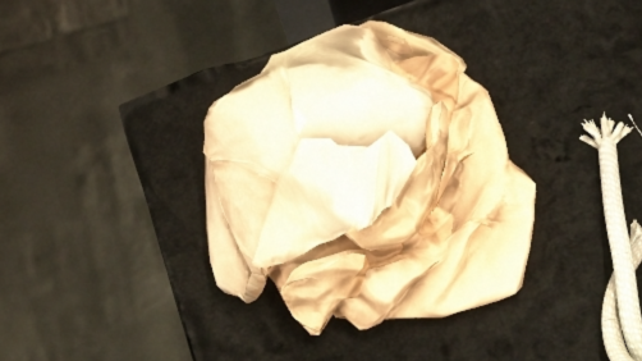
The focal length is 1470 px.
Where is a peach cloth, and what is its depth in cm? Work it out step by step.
Location: (307, 160)
Endpoints: (206, 199), (507, 153)
Apparent size = sqrt((507 - 206)**2 + (199 - 153)**2) = 304 px
Actual size ~ 19.4 cm
Distance from the camera = focal length * actual size / apparent size = 1470 * 19.4 / 304 = 93.8 cm
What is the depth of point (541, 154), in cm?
95.8
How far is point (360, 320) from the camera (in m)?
0.91
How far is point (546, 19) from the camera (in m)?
1.00
